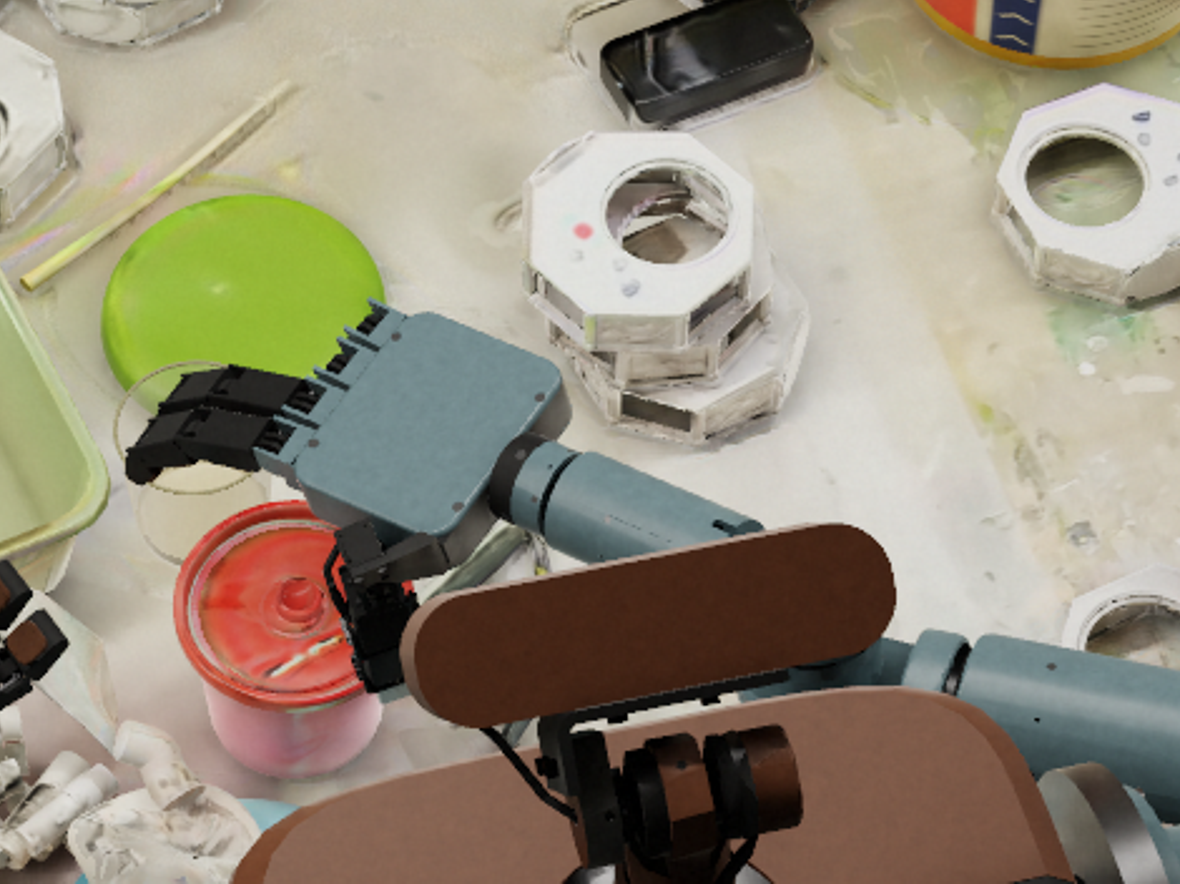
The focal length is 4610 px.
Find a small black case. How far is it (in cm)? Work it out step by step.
Position in the image: (661, 94)
Opposite edges: (610, 93), (803, 22)
Apparent size = sqrt((803 - 610)**2 + (93 - 22)**2) = 206 px
True size ~ 11.3 cm
Depth = focal length * true size / apparent size = 4610 * 11.3 / 206 = 252.9 cm
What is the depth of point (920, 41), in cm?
253.4
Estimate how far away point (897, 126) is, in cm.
250.0
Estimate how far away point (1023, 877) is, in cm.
157.1
